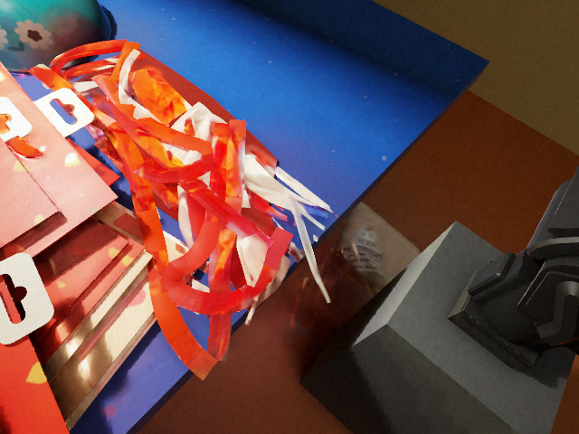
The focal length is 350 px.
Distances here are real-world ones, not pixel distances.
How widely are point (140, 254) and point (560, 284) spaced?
0.894 ft

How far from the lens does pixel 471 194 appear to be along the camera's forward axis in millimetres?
1001

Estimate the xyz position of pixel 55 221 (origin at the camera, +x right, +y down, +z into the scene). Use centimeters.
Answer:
(-16.2, 0.3, 24.0)

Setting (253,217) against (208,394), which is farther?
(208,394)

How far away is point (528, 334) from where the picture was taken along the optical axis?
0.25 meters

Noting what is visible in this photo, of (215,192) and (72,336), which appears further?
(215,192)

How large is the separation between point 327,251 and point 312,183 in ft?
1.68

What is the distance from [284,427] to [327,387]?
163mm

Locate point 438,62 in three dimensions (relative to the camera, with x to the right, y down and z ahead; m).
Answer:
(0.210, -0.218, 0.491)

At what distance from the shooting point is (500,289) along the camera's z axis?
25.6 cm

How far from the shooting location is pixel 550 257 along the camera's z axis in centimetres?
19.3

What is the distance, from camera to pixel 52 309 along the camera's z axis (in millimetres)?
204

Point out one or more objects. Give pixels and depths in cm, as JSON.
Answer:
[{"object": "loose red ribbon", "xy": [183, 334], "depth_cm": 25.2}]

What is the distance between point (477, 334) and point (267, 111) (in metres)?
0.30

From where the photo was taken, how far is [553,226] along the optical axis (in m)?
0.18

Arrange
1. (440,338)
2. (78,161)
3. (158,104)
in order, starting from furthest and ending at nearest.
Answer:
1. (158,104)
2. (440,338)
3. (78,161)

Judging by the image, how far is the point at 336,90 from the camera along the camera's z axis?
1.411 feet

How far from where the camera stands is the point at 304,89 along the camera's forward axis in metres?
0.42
